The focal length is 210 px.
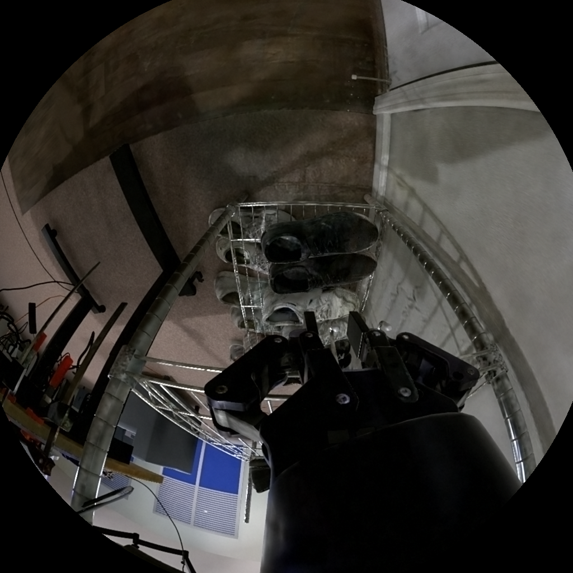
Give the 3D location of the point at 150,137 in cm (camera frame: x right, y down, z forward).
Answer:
(-42.8, -47.0, 45.6)

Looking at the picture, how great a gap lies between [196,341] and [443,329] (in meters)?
1.14

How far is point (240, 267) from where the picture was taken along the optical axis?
2.519 ft

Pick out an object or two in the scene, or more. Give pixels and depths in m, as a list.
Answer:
- wire shelf rack [489, 354]: 0.142 m
- black shoe [294, 242]: 0.500 m

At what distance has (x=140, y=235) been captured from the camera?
68.1 cm

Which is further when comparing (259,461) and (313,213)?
(313,213)

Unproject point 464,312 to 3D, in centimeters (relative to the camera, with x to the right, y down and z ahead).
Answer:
(21.7, 3.2, 19.5)

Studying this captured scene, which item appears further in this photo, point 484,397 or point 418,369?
point 484,397

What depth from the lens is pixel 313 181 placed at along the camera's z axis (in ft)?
1.85

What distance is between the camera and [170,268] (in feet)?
2.24

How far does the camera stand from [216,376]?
0.08 meters

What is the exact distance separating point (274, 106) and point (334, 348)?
1.989 feet

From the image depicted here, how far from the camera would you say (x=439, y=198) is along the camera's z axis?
27.6 cm

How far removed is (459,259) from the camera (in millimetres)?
245

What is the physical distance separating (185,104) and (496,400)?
91.2cm

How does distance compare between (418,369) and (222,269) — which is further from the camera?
(222,269)

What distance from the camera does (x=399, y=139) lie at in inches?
14.27

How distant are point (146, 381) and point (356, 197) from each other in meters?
0.67
